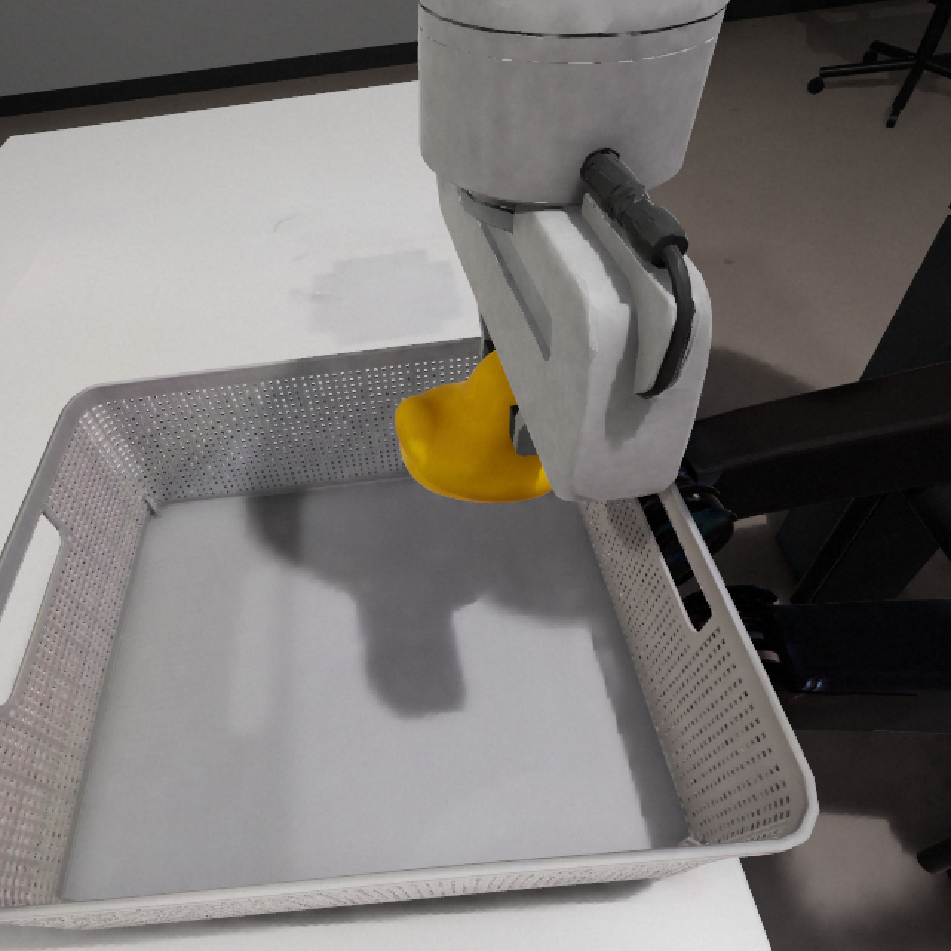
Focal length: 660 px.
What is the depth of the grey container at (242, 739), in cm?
34.6
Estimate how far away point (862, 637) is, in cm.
57.1
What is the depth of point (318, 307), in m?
0.67
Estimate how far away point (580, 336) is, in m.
0.17
